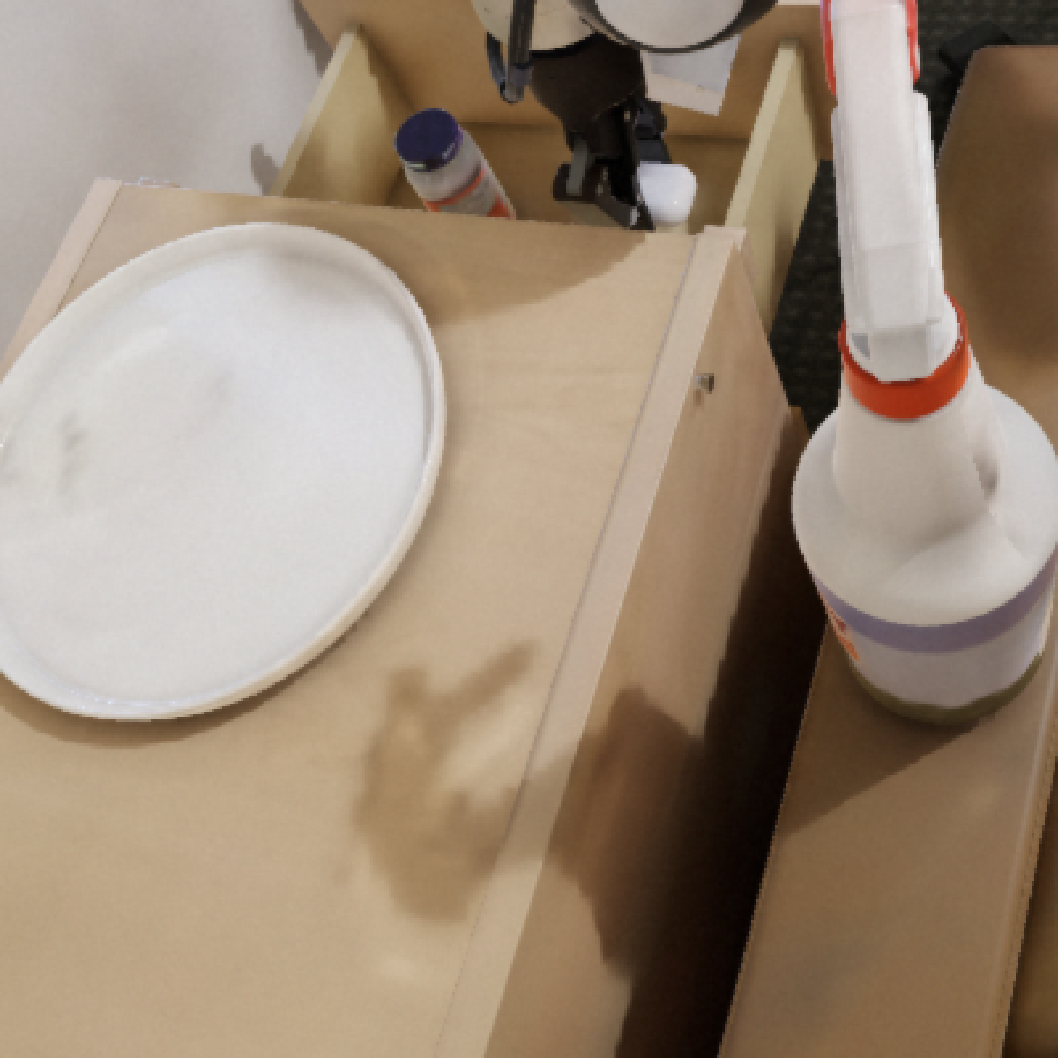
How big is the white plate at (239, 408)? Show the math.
Physical size ≈ 26.5 cm
Edge pixels: (2, 671), (396, 278)
Apparent size = √((396 - 2)² + (671 - 278)²) = 556 px
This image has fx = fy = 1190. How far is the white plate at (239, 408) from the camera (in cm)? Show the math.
Depth = focal length · physical size / apparent size = 1190 · 26.5 / 556 = 56.7 cm
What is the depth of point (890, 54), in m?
0.236
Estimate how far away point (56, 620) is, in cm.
57.2
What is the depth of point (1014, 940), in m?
0.464
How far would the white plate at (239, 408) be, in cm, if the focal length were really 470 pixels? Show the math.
Depth = focal length · physical size / apparent size = 470 · 26.5 / 556 = 22.4 cm
